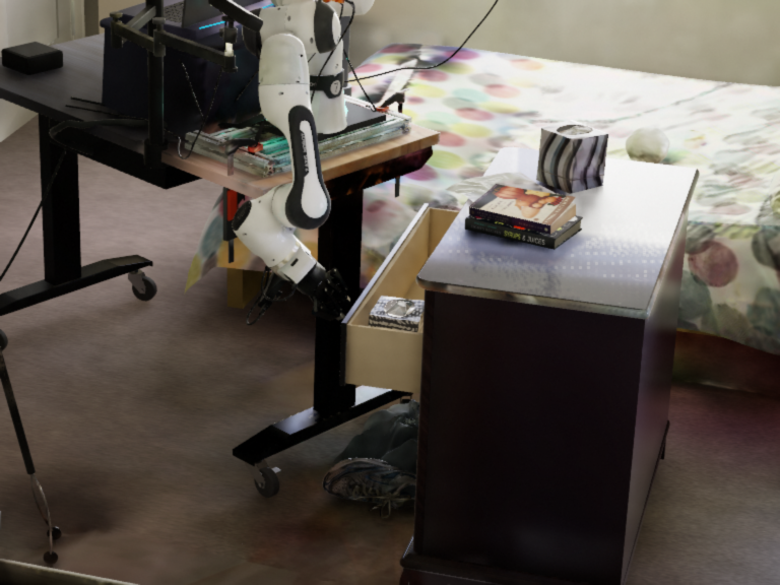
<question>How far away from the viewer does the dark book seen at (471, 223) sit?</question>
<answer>4.37 m</answer>
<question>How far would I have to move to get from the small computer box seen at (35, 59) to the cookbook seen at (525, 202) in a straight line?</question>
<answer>1.55 m</answer>
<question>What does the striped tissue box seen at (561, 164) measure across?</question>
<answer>0.16 m</answer>
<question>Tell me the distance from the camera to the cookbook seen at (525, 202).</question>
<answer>4.39 m</answer>
